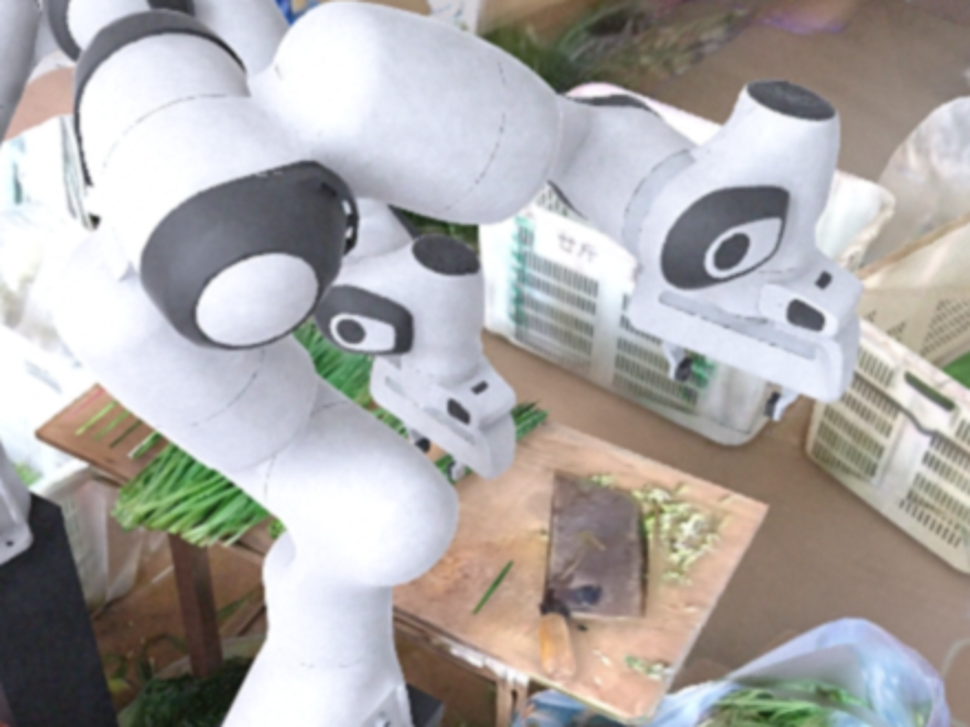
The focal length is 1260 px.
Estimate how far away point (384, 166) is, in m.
0.699
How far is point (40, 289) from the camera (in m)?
2.091
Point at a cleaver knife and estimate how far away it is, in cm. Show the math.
Pixel: (605, 551)
Endpoints: (544, 574), (648, 586)
Size in the image = √((648 − 544)² + (586 − 574)²) = 105 px
Physical size ≈ 11.4 cm
Depth = focal length × physical size / size in the image = 1260 × 11.4 / 105 = 136.8 cm
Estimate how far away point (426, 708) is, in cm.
122.3
